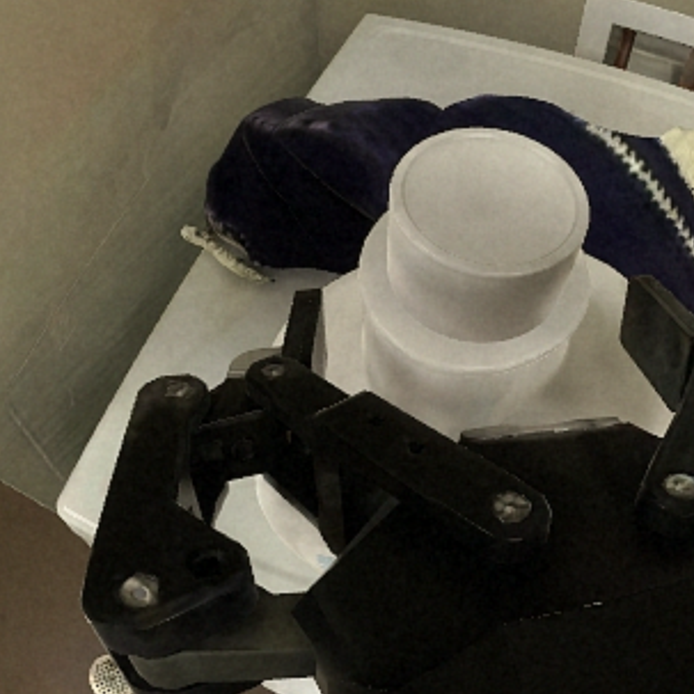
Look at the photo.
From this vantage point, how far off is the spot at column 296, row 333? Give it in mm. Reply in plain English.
It's about 136 mm away.
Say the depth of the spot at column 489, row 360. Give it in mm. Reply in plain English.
It's roughly 137 mm from the lens.
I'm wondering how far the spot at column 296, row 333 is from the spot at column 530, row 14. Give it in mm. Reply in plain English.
They're about 781 mm apart.
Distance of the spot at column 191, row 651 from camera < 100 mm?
Yes
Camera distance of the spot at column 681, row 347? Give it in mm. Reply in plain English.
Around 126 mm.
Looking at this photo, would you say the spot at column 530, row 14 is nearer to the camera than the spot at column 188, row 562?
No
